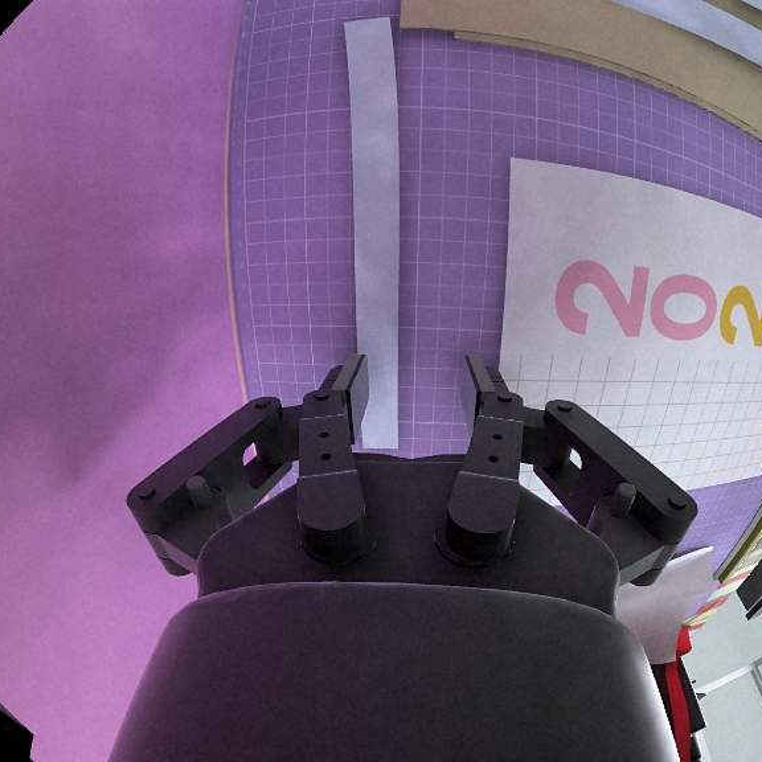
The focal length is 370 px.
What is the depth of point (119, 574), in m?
0.09
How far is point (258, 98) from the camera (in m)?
0.12
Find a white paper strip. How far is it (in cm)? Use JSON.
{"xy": [384, 164], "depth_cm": 13.6}
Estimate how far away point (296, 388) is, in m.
0.18
